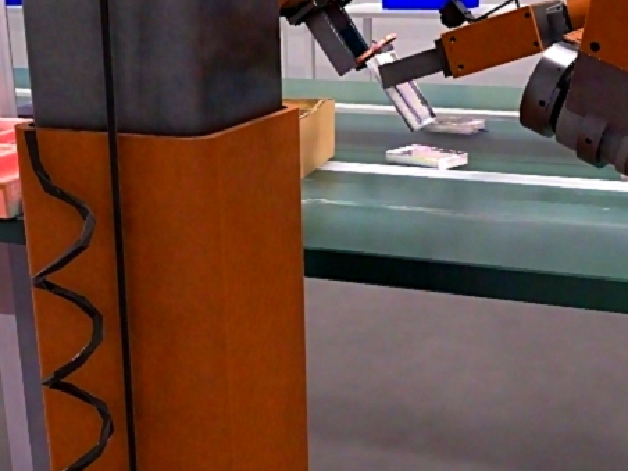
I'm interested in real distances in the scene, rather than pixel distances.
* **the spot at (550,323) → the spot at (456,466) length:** 0.8 metres
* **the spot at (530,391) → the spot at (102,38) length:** 1.9 metres
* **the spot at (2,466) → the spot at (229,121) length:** 1.6 metres
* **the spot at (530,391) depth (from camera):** 2.3 metres
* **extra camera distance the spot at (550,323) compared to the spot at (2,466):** 0.7 metres
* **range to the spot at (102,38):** 0.5 metres
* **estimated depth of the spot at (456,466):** 1.9 metres
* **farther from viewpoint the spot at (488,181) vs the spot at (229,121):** the spot at (488,181)
